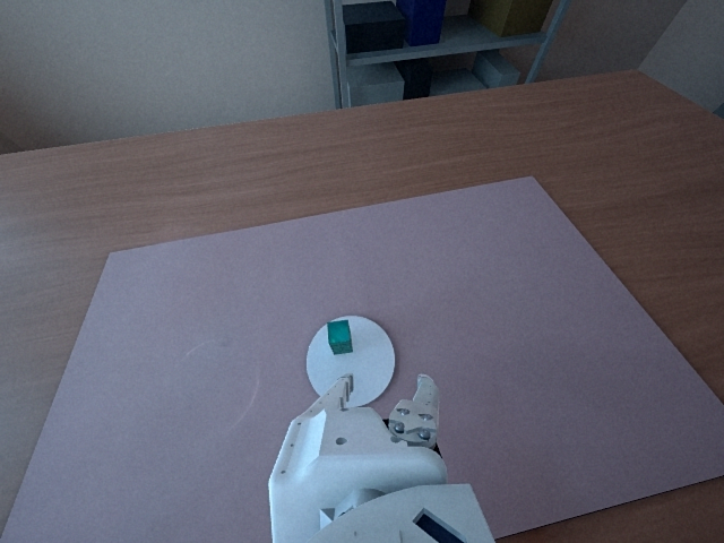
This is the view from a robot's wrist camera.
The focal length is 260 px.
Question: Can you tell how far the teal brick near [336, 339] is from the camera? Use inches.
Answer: Its depth is about 9.2in.

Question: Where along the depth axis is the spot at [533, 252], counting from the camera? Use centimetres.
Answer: About 33.0cm.

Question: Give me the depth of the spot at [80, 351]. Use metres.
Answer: Roughly 0.280m.

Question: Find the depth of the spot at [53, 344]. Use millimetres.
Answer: I'd estimate 287mm.

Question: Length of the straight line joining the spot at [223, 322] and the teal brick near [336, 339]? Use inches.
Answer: Estimated: 5.7in.

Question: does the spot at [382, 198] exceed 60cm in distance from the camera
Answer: no

